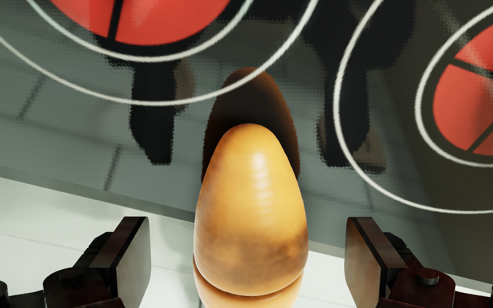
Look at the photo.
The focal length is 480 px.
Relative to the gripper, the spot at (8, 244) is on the left.
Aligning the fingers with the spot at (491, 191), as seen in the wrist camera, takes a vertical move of 0.013 meters up.
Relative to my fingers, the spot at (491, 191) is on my right.
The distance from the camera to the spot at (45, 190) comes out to 0.171 meters.
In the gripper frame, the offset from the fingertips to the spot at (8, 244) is 0.092 meters left, 0.013 meters down and 0.032 meters forward.
